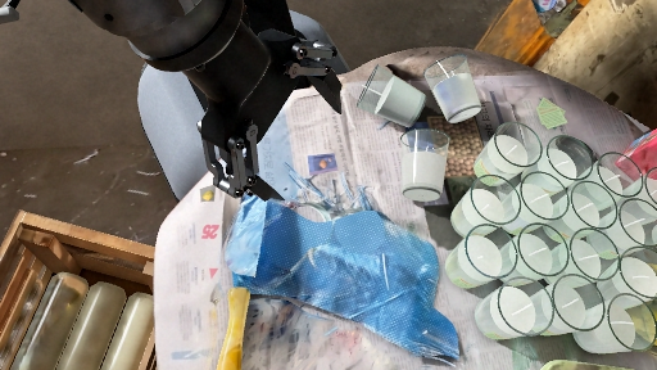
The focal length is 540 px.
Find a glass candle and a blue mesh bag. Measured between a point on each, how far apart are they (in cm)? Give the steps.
Glass candle: pixel (416, 179), depth: about 71.6 cm
Blue mesh bag: pixel (332, 248), depth: about 70.5 cm
Gap across the image: about 14.3 cm
Depth gap = 71.6 - 70.5 = 1.1 cm
Distance = sqrt(gap across the image^2 + depth gap^2) = sqrt(14.3^2 + 1.1^2) = 14.3 cm
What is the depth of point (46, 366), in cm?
111.8
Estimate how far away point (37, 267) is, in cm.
117.4
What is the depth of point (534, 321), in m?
0.661
